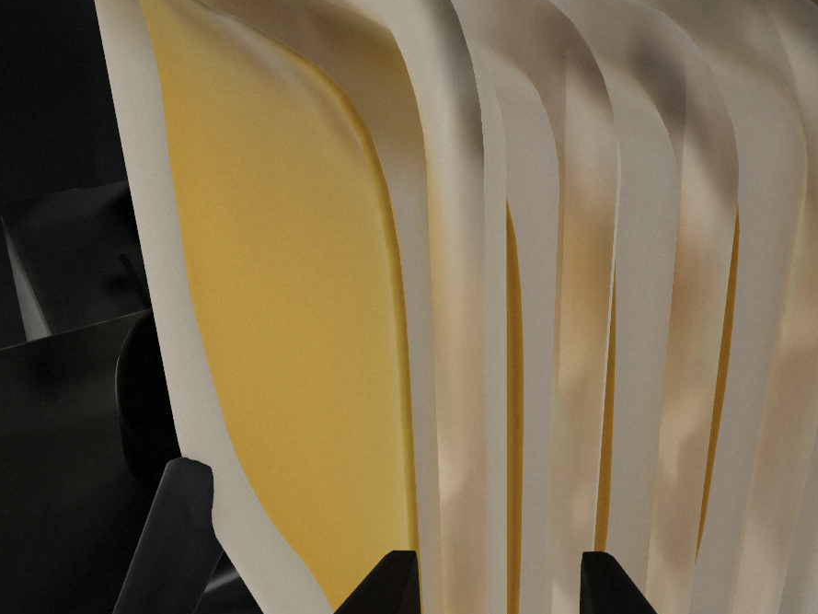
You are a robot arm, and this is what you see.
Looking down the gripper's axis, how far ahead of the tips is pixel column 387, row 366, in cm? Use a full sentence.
Pixel column 387, row 366 lies ahead of the gripper tips, along the gripper axis, by 2.4 cm.
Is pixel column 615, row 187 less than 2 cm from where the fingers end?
nope
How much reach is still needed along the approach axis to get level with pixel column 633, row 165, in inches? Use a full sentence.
The forward distance from the fingertips along the gripper's pointing direction to pixel column 633, row 165 is 1.7 in.
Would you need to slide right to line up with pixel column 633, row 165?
yep
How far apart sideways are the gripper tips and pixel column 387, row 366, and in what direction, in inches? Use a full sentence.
With respect to the gripper tips, the lateral displacement of pixel column 387, row 366 is 0.6 in left.
